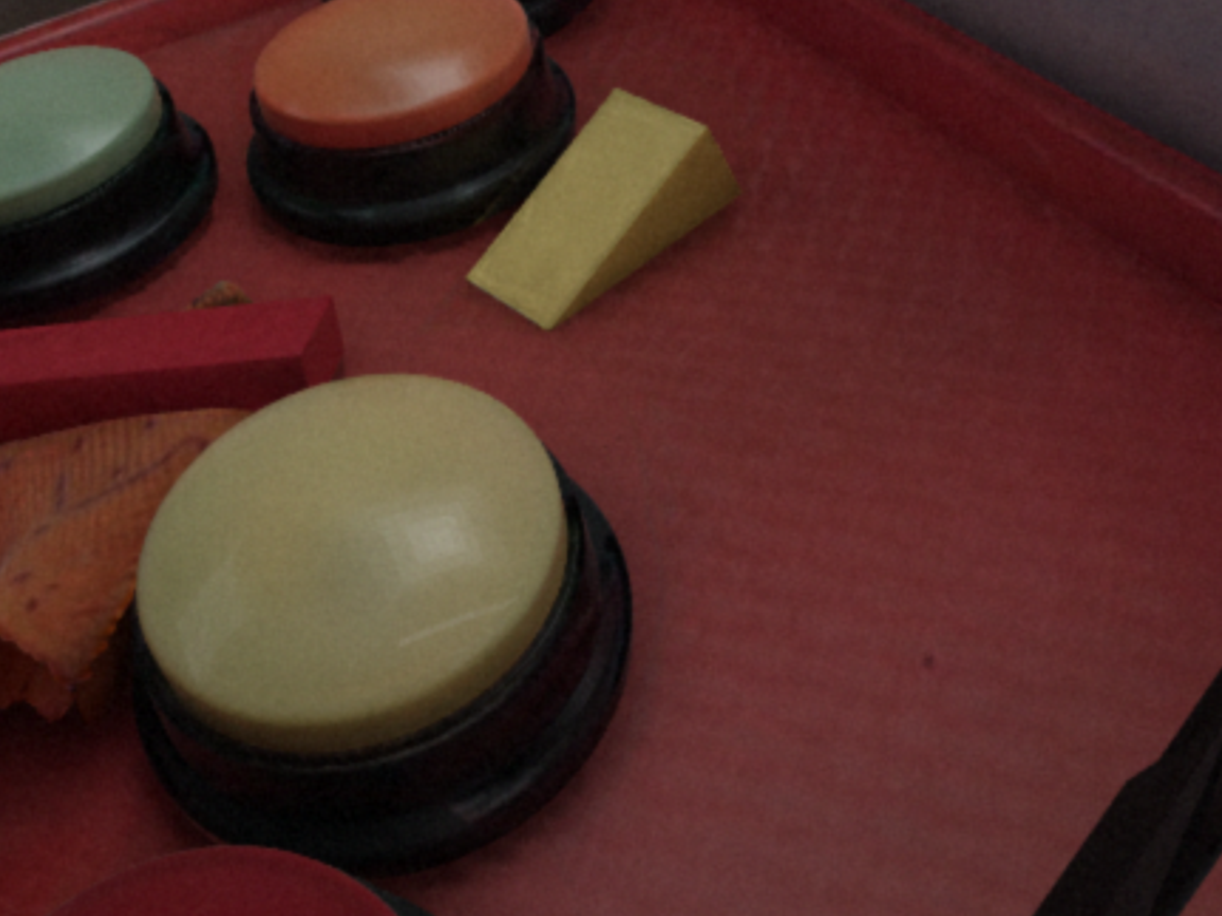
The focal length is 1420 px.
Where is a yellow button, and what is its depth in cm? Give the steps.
Pixel: (443, 656)
Edge pixels: (175, 802), (560, 464)
Span in pixels = √((560 - 175)² + (802 - 464)²) = 512 px
True span ≈ 8.1 cm
Distance = focal length · true span / span in pixels = 1420 · 8.1 / 512 = 22.5 cm
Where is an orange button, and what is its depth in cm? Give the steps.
Pixel: (350, 160)
Edge pixels: (246, 164), (555, 61)
Span in pixels = √((555 - 246)² + (164 - 61)²) = 326 px
True span ≈ 8.4 cm
Distance = focal length · true span / span in pixels = 1420 · 8.4 / 326 = 36.6 cm
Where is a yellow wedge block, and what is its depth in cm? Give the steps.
Pixel: (611, 225)
Edge pixels: (533, 321), (692, 121)
Span in pixels = √((692 - 533)² + (321 - 121)²) = 256 px
True span ≈ 5.8 cm
Distance = focal length · true span / span in pixels = 1420 · 5.8 / 256 = 32.2 cm
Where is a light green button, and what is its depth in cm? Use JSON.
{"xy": [26, 137], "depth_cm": 34.3}
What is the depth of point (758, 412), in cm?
28.0
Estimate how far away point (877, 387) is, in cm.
27.9
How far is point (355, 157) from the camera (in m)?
0.333
